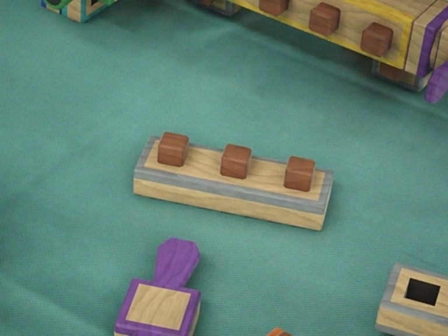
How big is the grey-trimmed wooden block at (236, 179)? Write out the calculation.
Physical span ≈ 9.6 cm
Opposite edges: (138, 160), (329, 197)
Span in the image = √((329 − 138)² + (197 − 160)²) = 195 px
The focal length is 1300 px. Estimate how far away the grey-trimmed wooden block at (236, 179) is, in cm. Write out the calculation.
Depth = focal length × physical span ÷ span in the image = 1300 × 9.6 ÷ 195 = 64.0 cm
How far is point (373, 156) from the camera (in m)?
0.689
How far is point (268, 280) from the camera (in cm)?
60.6
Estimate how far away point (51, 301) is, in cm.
58.4
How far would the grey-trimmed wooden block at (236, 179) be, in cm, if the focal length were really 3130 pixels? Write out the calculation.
Depth = focal length × physical span ÷ span in the image = 3130 × 9.6 ÷ 195 = 154.1 cm
